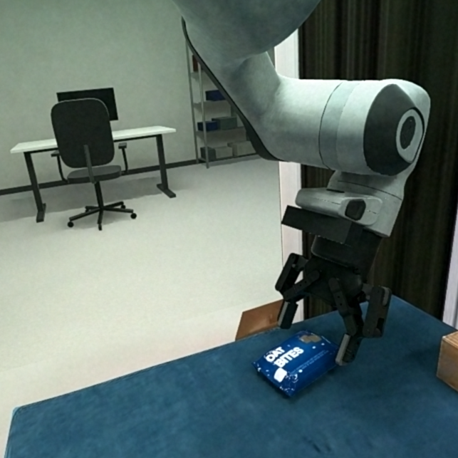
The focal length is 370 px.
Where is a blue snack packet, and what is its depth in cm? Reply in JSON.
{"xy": [301, 364], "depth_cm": 44.7}
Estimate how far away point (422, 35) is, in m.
0.78
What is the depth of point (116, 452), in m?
0.39
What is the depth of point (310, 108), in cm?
38.4
